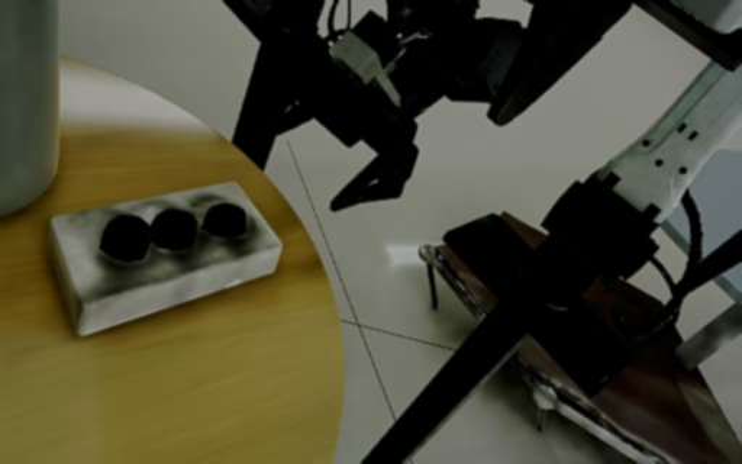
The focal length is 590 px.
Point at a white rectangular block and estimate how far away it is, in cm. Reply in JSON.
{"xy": [148, 241], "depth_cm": 42.3}
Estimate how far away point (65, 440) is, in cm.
35.1
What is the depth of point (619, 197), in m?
0.476
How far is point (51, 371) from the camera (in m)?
0.374
